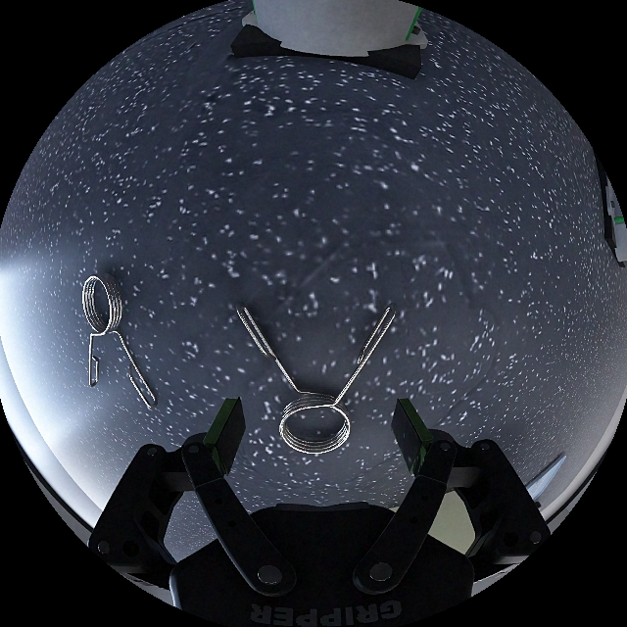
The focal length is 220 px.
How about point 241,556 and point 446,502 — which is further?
point 446,502

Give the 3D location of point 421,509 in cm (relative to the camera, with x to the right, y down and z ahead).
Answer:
(3.1, 5.6, 4.1)

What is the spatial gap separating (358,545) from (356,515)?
11 millimetres

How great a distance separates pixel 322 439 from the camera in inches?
7.14

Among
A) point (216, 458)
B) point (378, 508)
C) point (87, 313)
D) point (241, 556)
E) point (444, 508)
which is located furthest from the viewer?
point (444, 508)

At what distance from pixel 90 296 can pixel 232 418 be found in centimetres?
20.6

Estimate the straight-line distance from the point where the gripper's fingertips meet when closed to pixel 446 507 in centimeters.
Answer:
29.9

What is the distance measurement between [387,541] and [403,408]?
2.89 inches

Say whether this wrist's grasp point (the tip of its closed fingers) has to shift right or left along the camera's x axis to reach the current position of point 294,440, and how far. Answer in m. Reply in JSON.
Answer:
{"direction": "left", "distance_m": 0.020}

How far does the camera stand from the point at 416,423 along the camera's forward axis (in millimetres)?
87

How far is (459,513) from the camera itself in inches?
6.80

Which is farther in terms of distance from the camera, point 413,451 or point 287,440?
point 287,440

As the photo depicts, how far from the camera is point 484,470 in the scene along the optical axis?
0.05 metres

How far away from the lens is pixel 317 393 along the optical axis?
170 millimetres

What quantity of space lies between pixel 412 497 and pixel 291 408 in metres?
0.12

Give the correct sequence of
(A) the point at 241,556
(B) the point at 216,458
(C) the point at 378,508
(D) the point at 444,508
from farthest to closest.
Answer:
(D) the point at 444,508
(B) the point at 216,458
(C) the point at 378,508
(A) the point at 241,556

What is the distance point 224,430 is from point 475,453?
10.8cm

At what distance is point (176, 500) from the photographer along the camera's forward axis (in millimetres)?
60

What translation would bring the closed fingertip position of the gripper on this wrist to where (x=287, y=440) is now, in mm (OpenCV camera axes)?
(-24, 51, 37)

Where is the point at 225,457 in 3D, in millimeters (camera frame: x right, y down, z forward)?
(-40, 65, 82)

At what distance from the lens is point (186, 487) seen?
6.4 cm

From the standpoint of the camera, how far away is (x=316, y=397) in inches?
6.41

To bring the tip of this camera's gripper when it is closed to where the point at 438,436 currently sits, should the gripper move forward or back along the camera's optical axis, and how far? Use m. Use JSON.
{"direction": "back", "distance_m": 0.046}

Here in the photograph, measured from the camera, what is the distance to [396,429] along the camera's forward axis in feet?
0.35

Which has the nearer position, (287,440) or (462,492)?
(462,492)

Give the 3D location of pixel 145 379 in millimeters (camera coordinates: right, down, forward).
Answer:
(-169, 66, 174)

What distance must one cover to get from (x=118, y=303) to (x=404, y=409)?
0.762ft
